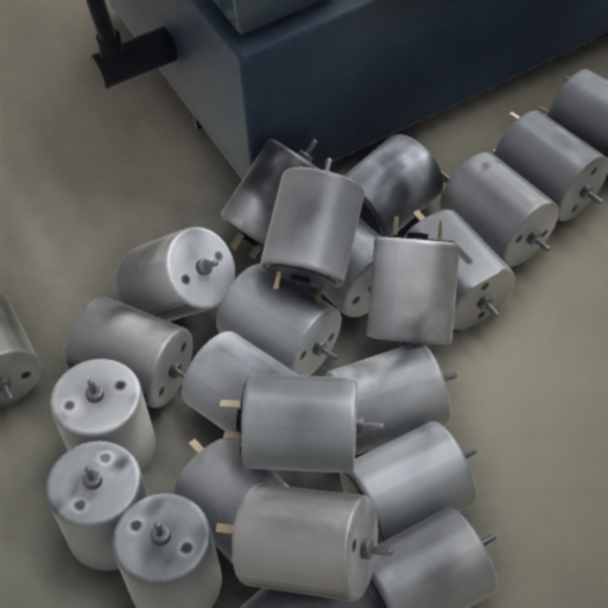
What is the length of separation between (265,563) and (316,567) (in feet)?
0.04

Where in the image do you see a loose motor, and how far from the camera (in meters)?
[279, 441], 0.294 meters

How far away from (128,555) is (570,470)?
122 millimetres

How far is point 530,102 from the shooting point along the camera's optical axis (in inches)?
16.18

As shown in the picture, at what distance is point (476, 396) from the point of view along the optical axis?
1.128ft

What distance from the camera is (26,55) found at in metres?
0.44

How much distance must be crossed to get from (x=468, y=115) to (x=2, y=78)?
0.17 m

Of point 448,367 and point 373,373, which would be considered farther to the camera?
point 448,367

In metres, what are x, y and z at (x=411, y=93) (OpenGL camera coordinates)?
(0.034, 0.067, -0.385)

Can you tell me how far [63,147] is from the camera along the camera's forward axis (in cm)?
40.8

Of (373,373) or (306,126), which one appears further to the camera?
(306,126)

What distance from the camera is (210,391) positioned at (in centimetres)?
32.5

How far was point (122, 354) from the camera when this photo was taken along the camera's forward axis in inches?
13.01

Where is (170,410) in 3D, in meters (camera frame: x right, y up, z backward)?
(-0.038, -0.030, -0.346)

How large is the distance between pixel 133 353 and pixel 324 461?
0.07m

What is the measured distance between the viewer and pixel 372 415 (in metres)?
0.32

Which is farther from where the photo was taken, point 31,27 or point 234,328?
point 31,27

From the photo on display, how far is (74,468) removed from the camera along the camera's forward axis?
0.30 m
